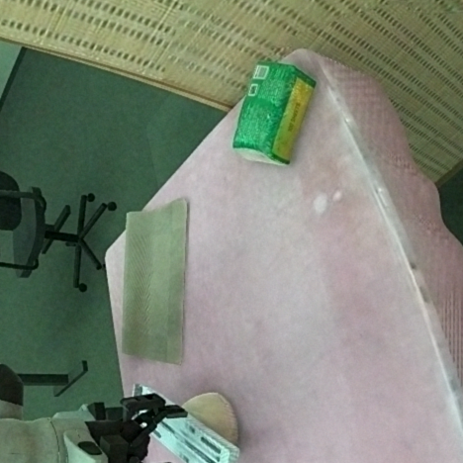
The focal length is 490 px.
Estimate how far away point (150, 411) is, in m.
0.684
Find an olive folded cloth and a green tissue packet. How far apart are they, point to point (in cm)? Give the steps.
Olive folded cloth: at (163, 246), depth ≈ 95.7 cm
Green tissue packet: at (283, 103), depth ≈ 64.1 cm
Gap in the image plane ≈ 24.9 cm
Depth gap = 95.7 - 64.1 = 31.6 cm
Distance = √(gap in the image plane² + depth gap²) = √(24.9² + 31.6²) = 40.2 cm
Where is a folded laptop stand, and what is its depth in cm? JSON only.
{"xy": [221, 455], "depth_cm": 64.6}
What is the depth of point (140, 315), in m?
1.002
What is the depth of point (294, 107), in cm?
64.9
